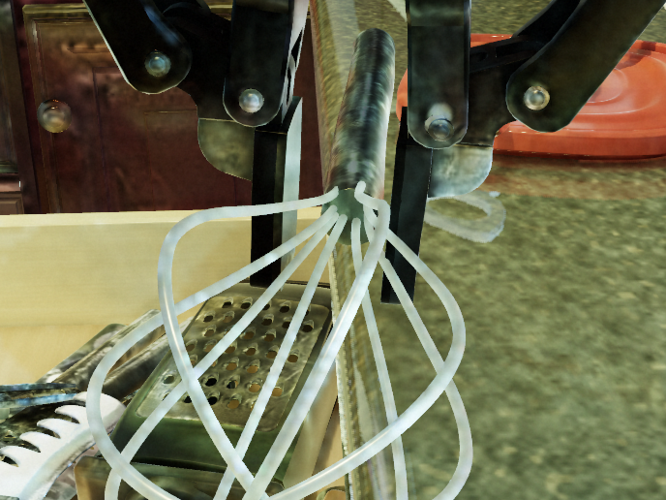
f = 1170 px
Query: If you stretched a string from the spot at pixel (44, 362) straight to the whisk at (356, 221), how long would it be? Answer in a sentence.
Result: As the crow flies, the spot at pixel (44, 362) to the whisk at (356, 221) is 18.4 in.
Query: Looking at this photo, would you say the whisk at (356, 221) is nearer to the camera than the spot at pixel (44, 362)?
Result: Yes
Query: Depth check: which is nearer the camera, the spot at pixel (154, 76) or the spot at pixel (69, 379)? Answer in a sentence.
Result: Between the spot at pixel (154, 76) and the spot at pixel (69, 379), the lens is nearest to the spot at pixel (154, 76).
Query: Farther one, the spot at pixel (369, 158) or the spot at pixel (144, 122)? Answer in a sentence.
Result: Between the spot at pixel (369, 158) and the spot at pixel (144, 122), the object deeper in the scene is the spot at pixel (144, 122).
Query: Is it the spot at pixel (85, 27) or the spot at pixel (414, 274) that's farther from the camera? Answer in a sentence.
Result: Seen from the camera, of the spot at pixel (85, 27) and the spot at pixel (414, 274) the further one is the spot at pixel (85, 27).
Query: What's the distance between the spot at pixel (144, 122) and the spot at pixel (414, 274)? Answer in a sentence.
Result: The straight-line distance between the spot at pixel (144, 122) and the spot at pixel (414, 274) is 32.7 in.
